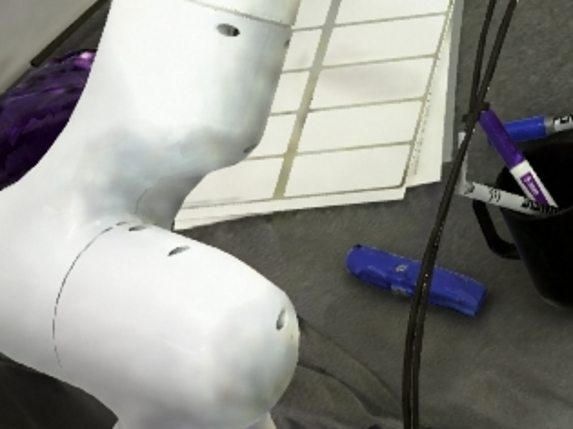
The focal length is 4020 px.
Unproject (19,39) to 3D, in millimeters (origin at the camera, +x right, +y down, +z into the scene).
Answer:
(-222, -146, 3356)

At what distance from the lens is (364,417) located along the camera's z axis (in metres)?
2.92

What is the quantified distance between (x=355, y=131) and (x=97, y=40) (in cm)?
30.6

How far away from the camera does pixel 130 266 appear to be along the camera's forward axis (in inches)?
94.41

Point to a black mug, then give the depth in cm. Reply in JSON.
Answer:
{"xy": [562, 269], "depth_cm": 289.9}

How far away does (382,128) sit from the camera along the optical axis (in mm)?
3158

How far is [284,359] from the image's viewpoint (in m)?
2.38

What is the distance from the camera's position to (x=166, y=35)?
2.39 metres

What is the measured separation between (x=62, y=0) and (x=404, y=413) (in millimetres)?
1072

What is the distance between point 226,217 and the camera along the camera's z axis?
3.14 metres

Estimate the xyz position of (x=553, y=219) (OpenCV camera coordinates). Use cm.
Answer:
(19.1, 0.3, 286.4)

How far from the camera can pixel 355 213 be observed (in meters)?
3.10

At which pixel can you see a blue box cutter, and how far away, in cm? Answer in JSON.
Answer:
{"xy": [359, 260], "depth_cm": 303.9}

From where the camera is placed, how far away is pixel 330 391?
2.94 meters
